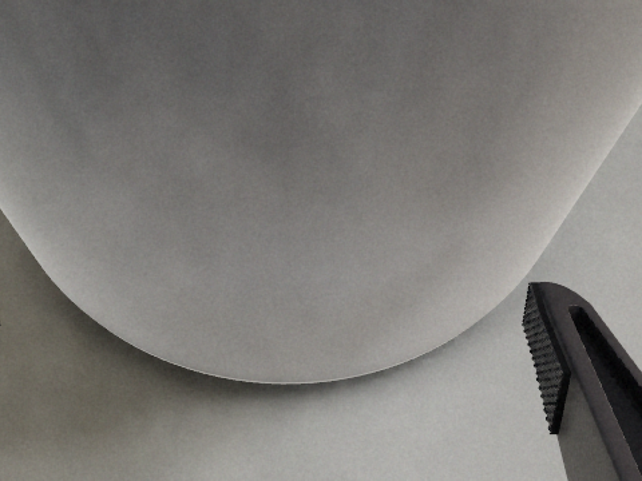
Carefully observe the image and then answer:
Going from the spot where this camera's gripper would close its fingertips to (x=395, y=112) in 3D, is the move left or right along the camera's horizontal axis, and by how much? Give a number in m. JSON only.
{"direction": "right", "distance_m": 0.022}

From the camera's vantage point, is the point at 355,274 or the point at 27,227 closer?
the point at 355,274

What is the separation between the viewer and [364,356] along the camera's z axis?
269 millimetres

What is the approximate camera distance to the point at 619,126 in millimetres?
213

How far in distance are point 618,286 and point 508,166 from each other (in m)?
0.14

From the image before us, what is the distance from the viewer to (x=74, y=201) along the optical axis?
0.19 meters

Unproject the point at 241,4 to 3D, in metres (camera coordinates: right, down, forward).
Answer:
(-0.010, -0.029, 0.124)

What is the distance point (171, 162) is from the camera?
0.17m

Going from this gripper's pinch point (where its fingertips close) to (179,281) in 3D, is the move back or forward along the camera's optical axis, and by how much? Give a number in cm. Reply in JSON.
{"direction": "forward", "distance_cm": 4.2}

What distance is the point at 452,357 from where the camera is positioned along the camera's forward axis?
0.30 meters

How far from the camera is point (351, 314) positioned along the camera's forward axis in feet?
0.77

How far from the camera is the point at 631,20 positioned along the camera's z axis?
0.15m

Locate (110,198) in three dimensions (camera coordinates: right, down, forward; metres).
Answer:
(-0.039, -0.008, 0.185)

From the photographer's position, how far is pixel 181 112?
14.9 cm

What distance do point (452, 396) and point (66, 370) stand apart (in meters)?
0.11

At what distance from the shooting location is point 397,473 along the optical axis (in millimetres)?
283

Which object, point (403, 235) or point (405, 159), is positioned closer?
point (405, 159)

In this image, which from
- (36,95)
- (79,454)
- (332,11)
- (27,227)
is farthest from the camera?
(79,454)

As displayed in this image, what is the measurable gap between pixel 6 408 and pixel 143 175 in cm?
14.5

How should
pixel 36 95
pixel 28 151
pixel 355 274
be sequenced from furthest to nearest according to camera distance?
pixel 355 274
pixel 28 151
pixel 36 95

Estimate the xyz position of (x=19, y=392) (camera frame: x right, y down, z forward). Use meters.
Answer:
(-0.088, 0.044, 0.291)

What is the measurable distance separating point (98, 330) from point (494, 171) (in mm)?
158

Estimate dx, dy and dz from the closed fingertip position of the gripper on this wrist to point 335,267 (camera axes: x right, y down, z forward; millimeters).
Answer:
(13, -6, 30)

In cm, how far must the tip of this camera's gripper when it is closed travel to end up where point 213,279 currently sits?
3.9

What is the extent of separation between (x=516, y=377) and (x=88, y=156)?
0.17 meters

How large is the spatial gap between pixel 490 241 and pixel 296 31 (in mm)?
103

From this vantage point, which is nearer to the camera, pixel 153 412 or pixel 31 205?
pixel 31 205
